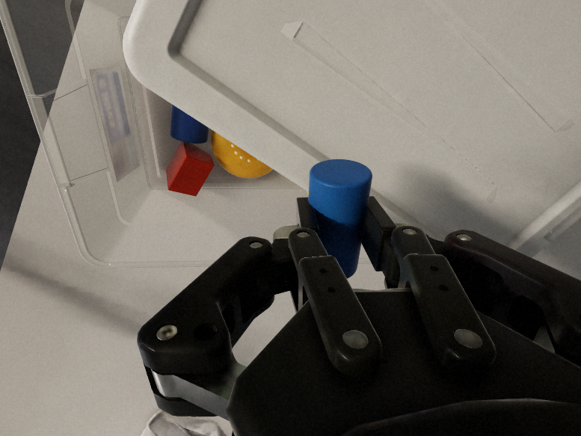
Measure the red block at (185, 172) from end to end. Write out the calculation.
Real size: about 5.1 cm
Edge pixels: (175, 191), (200, 148)
Size in the image = sqrt((200 - 175)^2 + (191 - 148)^2) = 50 px
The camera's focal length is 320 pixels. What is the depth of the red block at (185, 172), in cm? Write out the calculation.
Distance = focal length * real size / size in the image = 320 * 5.1 / 50 = 32.6 cm
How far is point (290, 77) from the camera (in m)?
0.194
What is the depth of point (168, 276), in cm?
41.0
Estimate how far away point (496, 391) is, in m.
0.068
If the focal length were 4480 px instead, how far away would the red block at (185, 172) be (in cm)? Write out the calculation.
Distance = focal length * real size / size in the image = 4480 * 5.1 / 50 = 457.0 cm
